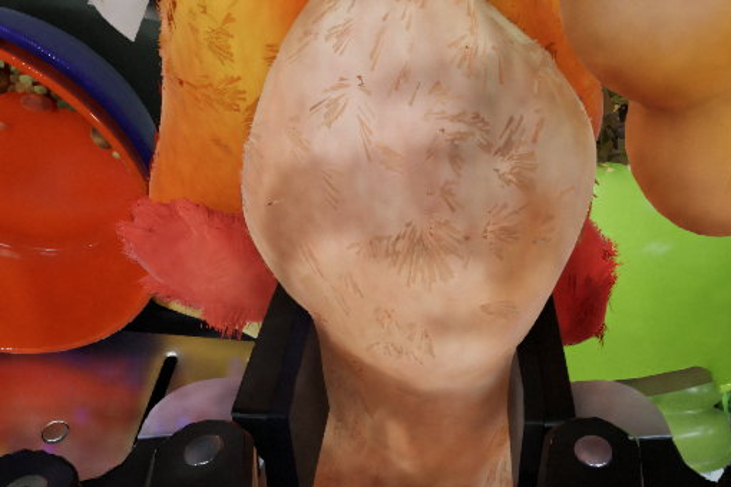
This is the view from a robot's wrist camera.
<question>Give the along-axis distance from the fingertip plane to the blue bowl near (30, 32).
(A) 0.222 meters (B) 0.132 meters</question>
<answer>B</answer>
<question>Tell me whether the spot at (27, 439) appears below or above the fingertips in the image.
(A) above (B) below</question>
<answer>B</answer>
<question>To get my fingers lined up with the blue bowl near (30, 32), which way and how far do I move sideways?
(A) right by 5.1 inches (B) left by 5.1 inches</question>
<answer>B</answer>
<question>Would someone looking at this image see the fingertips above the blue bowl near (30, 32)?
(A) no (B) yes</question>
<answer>A</answer>
